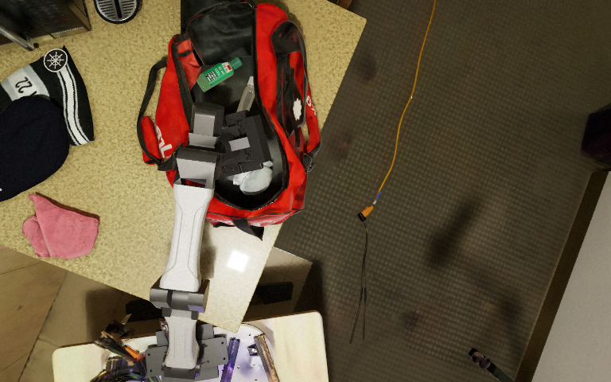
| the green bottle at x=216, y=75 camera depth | 41.2 inches. |
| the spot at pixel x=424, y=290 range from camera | 79.8 inches. |
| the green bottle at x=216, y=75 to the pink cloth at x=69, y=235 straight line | 19.5 inches. |
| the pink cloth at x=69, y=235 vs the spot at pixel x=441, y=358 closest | The pink cloth at x=69, y=235. |
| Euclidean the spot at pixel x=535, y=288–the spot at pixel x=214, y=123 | 74.7 inches. |
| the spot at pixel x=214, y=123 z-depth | 31.0 inches. |
